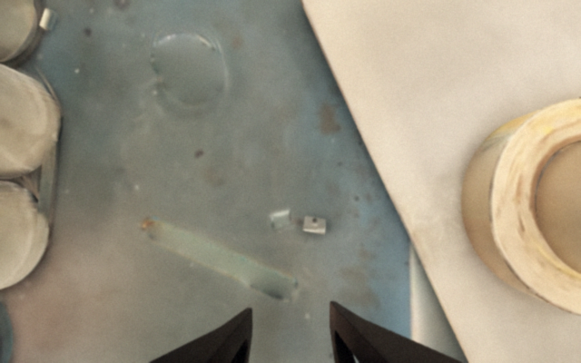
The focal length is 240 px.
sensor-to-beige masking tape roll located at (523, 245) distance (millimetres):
148
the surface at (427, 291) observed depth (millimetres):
189
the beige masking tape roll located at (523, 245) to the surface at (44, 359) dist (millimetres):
349
